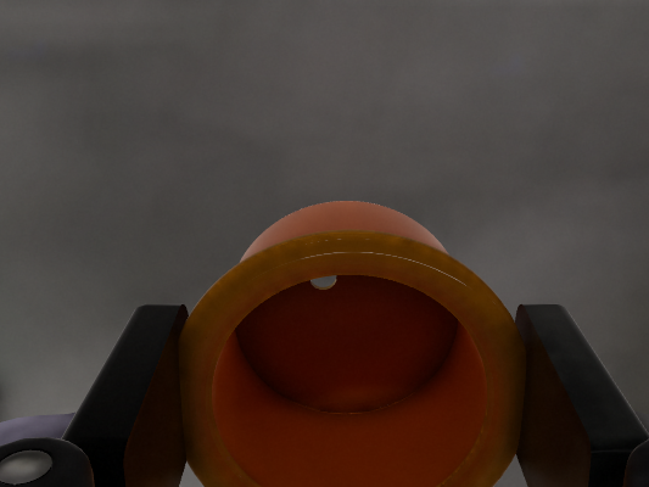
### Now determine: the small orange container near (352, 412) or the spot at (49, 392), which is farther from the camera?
The spot at (49, 392) is the more distant one.

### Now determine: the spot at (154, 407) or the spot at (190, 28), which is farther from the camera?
The spot at (190, 28) is the more distant one.

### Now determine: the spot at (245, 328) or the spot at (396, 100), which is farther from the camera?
The spot at (396, 100) is the more distant one.

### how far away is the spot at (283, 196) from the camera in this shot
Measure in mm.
205mm.

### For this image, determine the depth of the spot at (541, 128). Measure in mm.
199mm.

